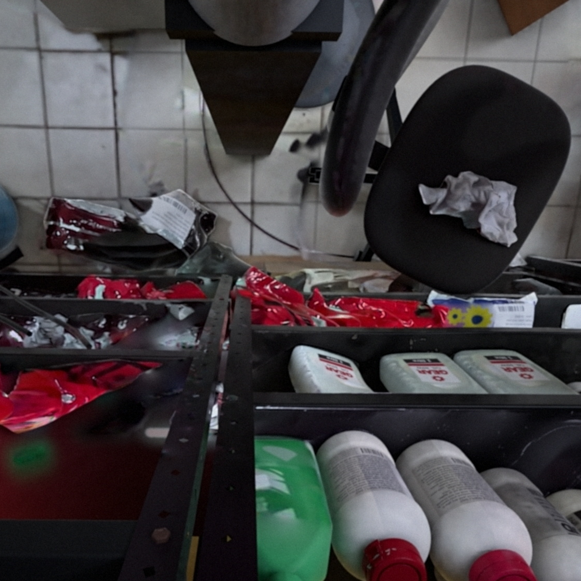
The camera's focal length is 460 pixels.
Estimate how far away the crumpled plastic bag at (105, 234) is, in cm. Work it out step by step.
Real size ≈ 50.4 cm
Edges: (43, 218), (190, 257)
Size in pixels = sqrt((190 - 43)^2 + (257 - 218)^2) = 152 px
Depth = focal length * real size / size in pixels = 460 * 50.4 / 152 = 152.5 cm
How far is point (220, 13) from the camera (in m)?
0.415
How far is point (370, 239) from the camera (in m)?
1.068
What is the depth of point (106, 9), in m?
1.189
